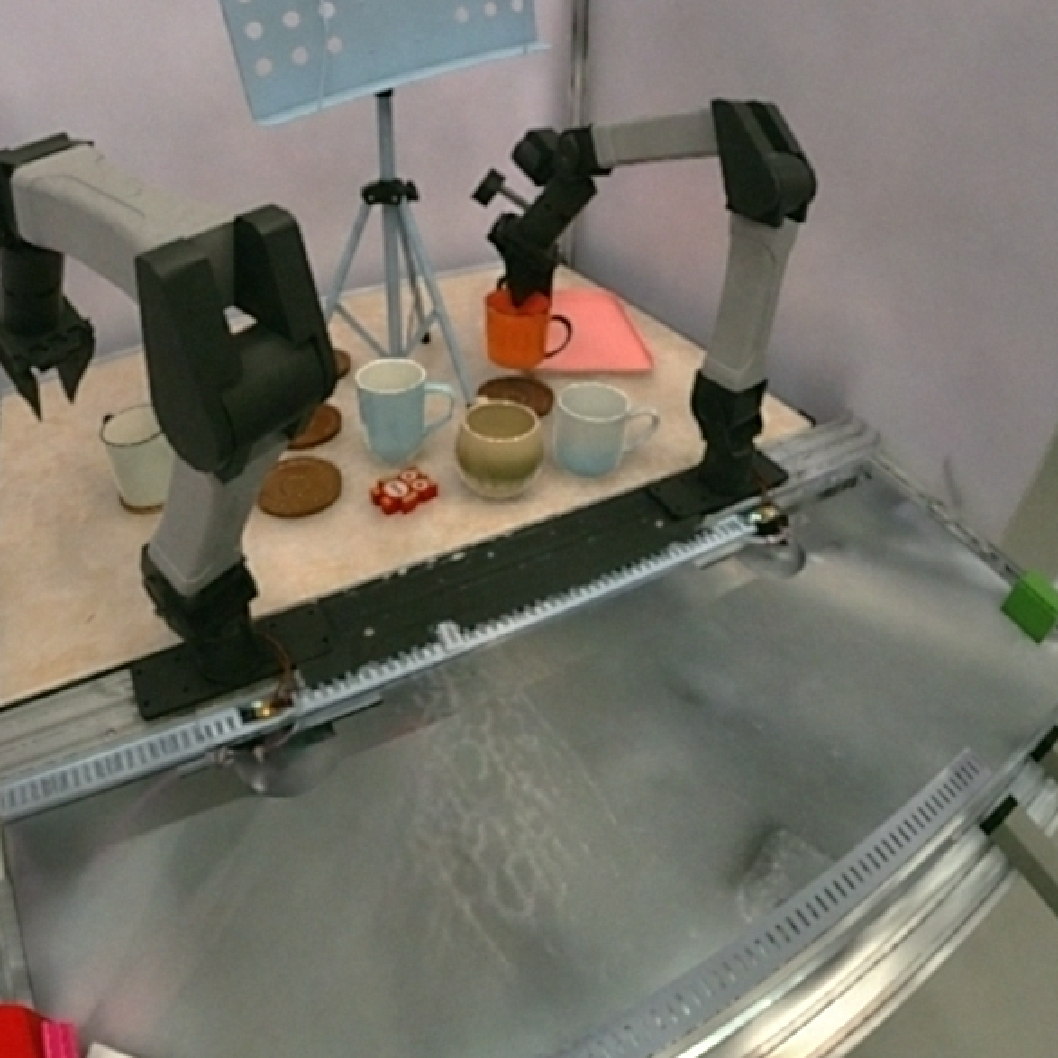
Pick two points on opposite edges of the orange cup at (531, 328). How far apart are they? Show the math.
Real size ≈ 11.7 cm
Opposite edges: (484, 328), (573, 328)
Size in the image = 573 − 484 = 89 px
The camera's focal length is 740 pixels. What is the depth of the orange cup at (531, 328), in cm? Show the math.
Distance = focal length × real size / size in the image = 740 × 11.7 / 89 = 97.3 cm
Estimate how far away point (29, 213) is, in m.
0.40
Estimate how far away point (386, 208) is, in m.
0.86
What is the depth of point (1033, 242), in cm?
60.6
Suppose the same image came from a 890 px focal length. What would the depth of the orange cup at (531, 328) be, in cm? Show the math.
Distance = focal length × real size / size in the image = 890 × 11.7 / 89 = 117.0 cm
